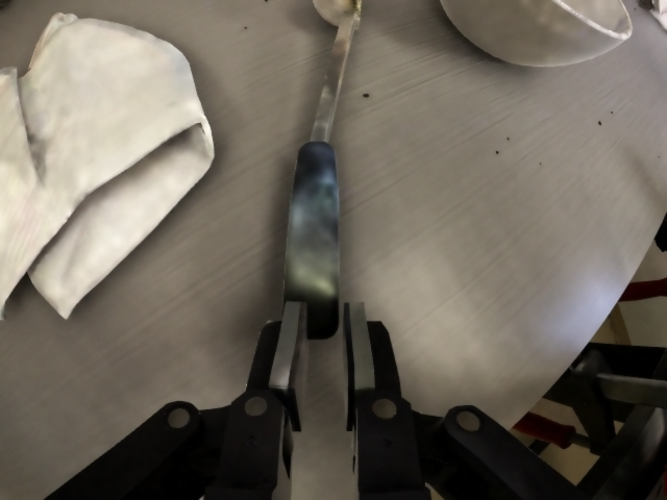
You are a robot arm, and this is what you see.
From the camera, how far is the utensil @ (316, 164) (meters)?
~0.118 m
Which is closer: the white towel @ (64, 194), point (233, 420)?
point (233, 420)
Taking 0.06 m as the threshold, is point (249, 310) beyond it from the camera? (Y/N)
Y
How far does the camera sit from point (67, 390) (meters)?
~0.112 m
